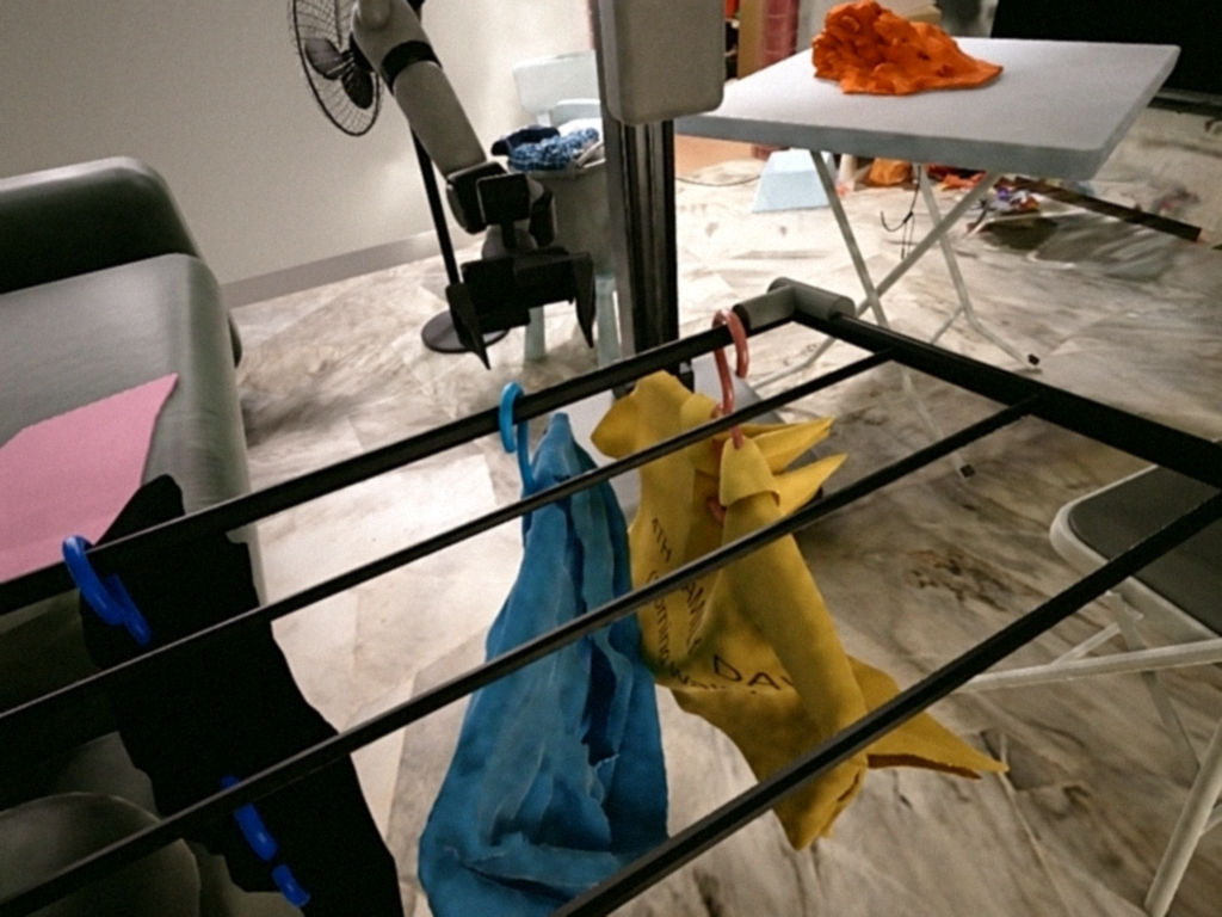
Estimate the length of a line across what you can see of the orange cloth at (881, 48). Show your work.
Physical size: about 30.3 cm
Edges: (811, 44), (965, 53)
Apparent size = sqrt((965 - 811)^2 + (53 - 44)^2) = 154 px
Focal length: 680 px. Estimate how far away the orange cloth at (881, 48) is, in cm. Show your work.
Distance = focal length * physical size / apparent size = 680 * 30.3 / 154 = 133.8 cm
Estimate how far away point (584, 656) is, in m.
0.679
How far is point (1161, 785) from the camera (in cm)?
99.9
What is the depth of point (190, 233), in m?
1.975
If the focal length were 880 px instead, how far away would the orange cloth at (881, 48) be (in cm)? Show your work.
Distance = focal length * physical size / apparent size = 880 * 30.3 / 154 = 173.1 cm
